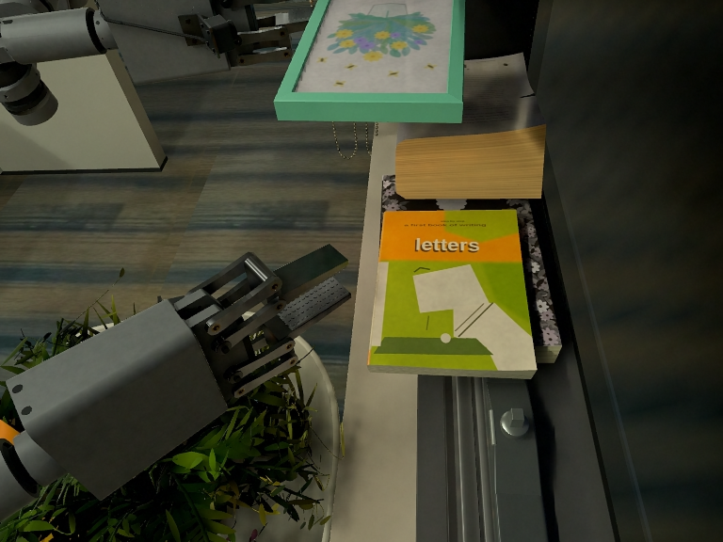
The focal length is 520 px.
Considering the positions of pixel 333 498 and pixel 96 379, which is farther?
pixel 333 498

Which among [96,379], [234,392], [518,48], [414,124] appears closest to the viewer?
[96,379]

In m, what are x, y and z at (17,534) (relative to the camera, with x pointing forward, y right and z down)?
(0.381, -0.253, 0.193)

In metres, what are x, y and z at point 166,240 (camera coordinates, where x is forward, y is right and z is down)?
(1.939, -0.730, -0.114)

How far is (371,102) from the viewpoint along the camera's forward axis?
0.359m

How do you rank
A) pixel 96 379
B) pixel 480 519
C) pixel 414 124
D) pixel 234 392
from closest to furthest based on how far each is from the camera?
pixel 96 379 → pixel 480 519 → pixel 234 392 → pixel 414 124

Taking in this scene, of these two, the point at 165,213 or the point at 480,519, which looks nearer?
the point at 480,519

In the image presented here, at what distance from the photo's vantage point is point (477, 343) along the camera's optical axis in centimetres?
36.0

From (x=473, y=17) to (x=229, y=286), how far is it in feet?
4.533

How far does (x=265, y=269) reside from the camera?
1.083ft

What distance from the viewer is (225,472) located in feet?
1.282

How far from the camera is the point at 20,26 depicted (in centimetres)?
46.3

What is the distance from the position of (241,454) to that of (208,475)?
0.095ft

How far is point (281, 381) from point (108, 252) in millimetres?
1737

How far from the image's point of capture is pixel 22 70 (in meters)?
0.502

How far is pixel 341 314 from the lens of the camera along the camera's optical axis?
164.4 cm

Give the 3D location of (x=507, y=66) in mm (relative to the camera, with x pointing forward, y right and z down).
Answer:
(548, 155, -216)

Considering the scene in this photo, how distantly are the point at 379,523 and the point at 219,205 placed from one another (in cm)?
177.6

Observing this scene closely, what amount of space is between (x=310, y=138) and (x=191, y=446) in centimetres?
197.4

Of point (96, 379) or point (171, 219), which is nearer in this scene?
point (96, 379)

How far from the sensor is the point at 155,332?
0.984ft

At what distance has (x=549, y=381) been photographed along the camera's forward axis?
0.376 metres

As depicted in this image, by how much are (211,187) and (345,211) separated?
590 mm
